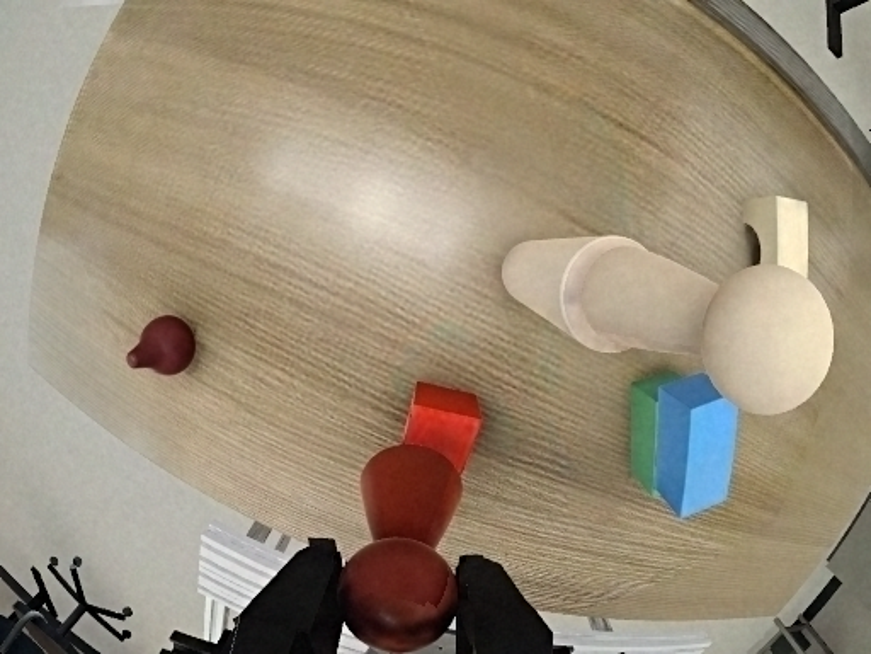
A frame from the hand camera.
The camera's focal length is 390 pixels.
Would a move to the left bring the gripper in line with the blue rectangular block at [683, 436]? Write 1 for yes and 0 for no.
Answer: 0
Where is the green rectangular block at [647, 394] relative to my fingertips, in my own frame, in m?
Answer: right 0.112 / up 0.025 / forward 0.079
In the gripper's frame of reference, is the blue rectangular block at [683, 436] up or down from the jaws' axis, and how much, in m?
Answer: up 0.017
In the direction the fingers point, how far is the blue rectangular block at [683, 436] ahead of the jaws, in m? Just the number.
Answer: 0.045
